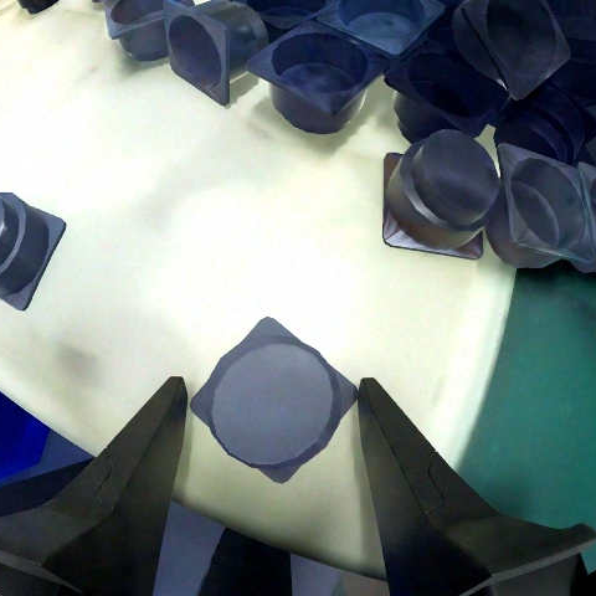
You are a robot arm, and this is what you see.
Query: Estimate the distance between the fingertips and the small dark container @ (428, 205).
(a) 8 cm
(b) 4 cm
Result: a
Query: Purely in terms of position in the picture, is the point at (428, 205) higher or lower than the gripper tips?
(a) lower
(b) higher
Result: b
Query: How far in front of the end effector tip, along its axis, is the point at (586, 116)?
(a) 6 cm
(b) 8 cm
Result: a
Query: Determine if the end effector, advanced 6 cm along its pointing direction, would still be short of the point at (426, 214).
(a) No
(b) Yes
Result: a
